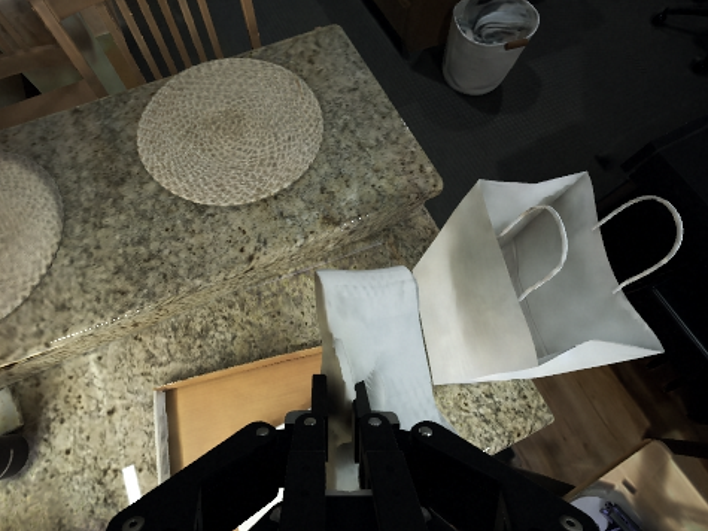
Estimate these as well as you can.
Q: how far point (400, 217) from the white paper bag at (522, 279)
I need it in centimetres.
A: 27.3 cm.
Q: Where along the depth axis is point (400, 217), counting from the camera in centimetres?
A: 79.0 cm.
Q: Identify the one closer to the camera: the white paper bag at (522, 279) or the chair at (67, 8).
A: The white paper bag.
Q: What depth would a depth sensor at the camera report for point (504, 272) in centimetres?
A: 43.1 cm.
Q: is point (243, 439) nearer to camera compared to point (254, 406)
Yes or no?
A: Yes.
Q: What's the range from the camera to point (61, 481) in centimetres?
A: 59.1 cm.
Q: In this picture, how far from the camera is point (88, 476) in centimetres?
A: 59.7 cm.
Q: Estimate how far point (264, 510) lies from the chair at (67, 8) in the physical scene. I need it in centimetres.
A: 109.4 cm.
